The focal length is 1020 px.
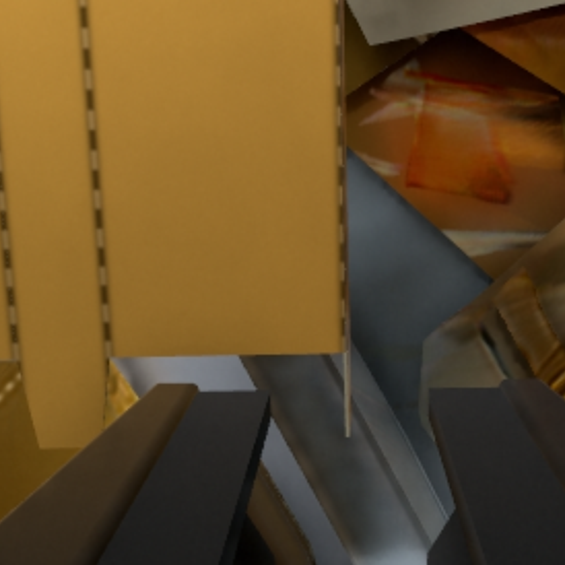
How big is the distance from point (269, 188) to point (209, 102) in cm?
1.1

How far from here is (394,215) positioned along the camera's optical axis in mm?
296

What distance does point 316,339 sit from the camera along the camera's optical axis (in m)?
0.12

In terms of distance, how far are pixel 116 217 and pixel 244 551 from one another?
0.129 feet

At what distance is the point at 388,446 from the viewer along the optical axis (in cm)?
28.2

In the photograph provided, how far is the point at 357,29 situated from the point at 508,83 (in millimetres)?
43

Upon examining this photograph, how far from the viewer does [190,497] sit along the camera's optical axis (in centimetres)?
7.4

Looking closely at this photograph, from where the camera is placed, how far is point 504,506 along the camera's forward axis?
0.07 metres

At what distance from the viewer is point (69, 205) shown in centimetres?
11.5

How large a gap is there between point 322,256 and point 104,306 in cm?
2.5

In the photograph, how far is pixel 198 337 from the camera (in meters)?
0.12

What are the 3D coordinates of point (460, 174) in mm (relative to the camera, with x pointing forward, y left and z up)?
(283, -49, 30)

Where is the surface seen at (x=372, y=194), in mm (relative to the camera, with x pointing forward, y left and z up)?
(297, -26, 25)

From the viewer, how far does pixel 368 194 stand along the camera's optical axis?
11.70 inches

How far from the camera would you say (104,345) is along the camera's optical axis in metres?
0.12

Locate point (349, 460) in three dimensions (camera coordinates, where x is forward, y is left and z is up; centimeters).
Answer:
(21.4, -1.4, -3.8)
